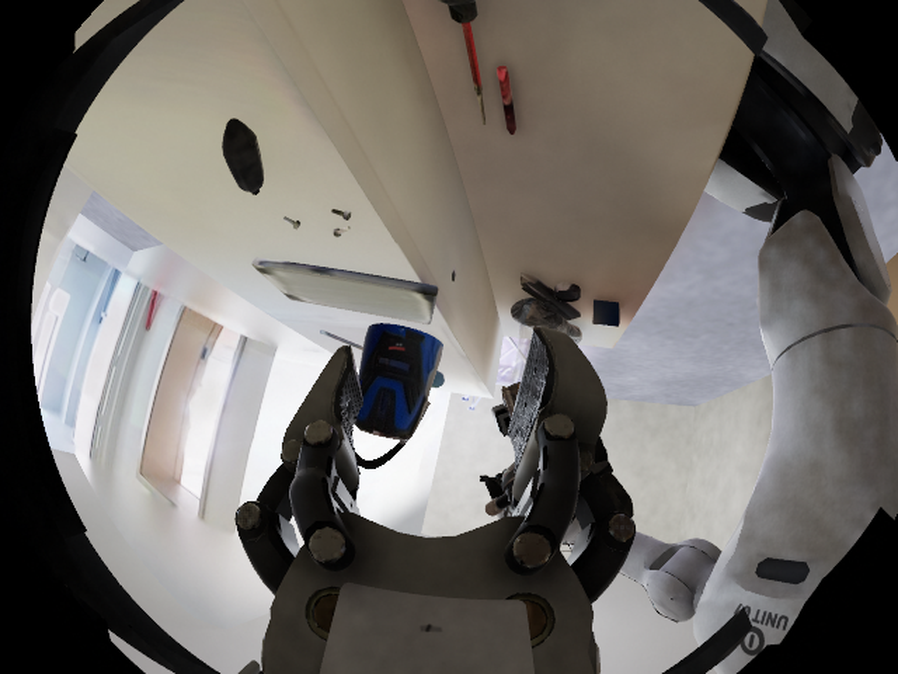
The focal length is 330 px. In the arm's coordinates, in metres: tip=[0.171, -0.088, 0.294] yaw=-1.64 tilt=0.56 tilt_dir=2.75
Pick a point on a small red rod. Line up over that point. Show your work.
Small red rod: at (511, 117)
Going straight down, the gripper lands at: (500, 78)
Error right in the picture ≈ 0.014 m
Error up in the picture ≈ -0.037 m
Picture right, in the arm's axes = (cos(yaw), sin(yaw)) = (cos(-1.64), sin(-1.64)) = (-0.069, -0.998)
Picture up, in the arm's axes = (-sin(yaw), cos(yaw)) = (0.998, -0.069)
Move = error right · picture right + error up · picture up = 0.014 · (-0.069, -0.998) + (-0.037) · (0.998, -0.069) = (-0.038, -0.011) m
Goal = tip + move = (0.171, -0.088) + (-0.038, -0.011) = (0.133, -0.099) m
Distance to move = √((-0.038)² + (-0.011)²) = 0.040 m
Lined up to begin with (within 0.02 m)? 0.040 ≥ 0.02, so no
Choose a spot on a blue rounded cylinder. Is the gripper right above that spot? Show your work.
Blue rounded cylinder: at (389, 399)
Going straight down, the gripper lands at: (500, 78)
Error right in the picture ≈ -0.061 m
Error up in the picture ≈ -0.224 m
Picture right, in the arm's axes = (cos(yaw), sin(yaw)) = (cos(-1.64), sin(-1.64)) = (-0.069, -0.998)
Picture up, in the arm's axes = (-sin(yaw), cos(yaw)) = (0.998, -0.069)
Move = error right · picture right + error up · picture up = -0.061 · (-0.069, -0.998) + (-0.224) · (0.998, -0.069) = (-0.219, 0.076) m
Goal = tip + move = (0.171, -0.088) + (-0.219, 0.076) = (-0.048, -0.012) m
Distance to move = √((-0.219)² + 0.076²) = 0.232 m
Lined up (within 0.02 m)? 0.232 ≥ 0.02, so no
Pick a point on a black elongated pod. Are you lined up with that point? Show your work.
Black elongated pod: at (243, 159)
Going straight down, the gripper lands at: (500, 78)
Error right in the picture ≈ -0.111 m
Error up in the picture ≈ 0.039 m, ignoring height (the point only appears below the landing spot because of the viewpoint)
Picture right, in the arm's axes = (cos(yaw), sin(yaw)) = (cos(-1.64), sin(-1.64)) = (-0.069, -0.998)
Picture up, in the arm's axes = (-sin(yaw), cos(yaw)) = (0.998, -0.069)
Move = error right · picture right + error up · picture up = -0.111 · (-0.069, -0.998) + 0.039 · (0.998, -0.069) = (0.047, 0.108) m
Goal = tip + move = (0.171, -0.088) + (0.047, 0.108) = (0.218, 0.020) m
Distance to move = √(0.047² + 0.108²) = 0.118 m
Lined up (within 0.02 m)? 0.118 ≥ 0.02, so no
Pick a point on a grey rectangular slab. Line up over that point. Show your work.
Grey rectangular slab: at (396, 292)
Going straight down, the gripper lands at: (500, 78)
Error right in the picture ≈ -0.054 m
Error up in the picture ≈ -0.109 m
Picture right, in the arm's axes = (cos(yaw), sin(yaw)) = (cos(-1.64), sin(-1.64)) = (-0.069, -0.998)
Picture up, in the arm's axes = (-sin(yaw), cos(yaw)) = (0.998, -0.069)
Move = error right · picture right + error up · picture up = -0.054 · (-0.069, -0.998) + (-0.109) · (0.998, -0.069) = (-0.105, 0.061) m
Goal = tip + move = (0.171, -0.088) + (-0.105, 0.061) = (0.066, -0.027) m
Distance to move = √((-0.105)² + 0.061²) = 0.121 m
Lined up to begin with (within 0.02 m)? 0.121 ≥ 0.02, so no
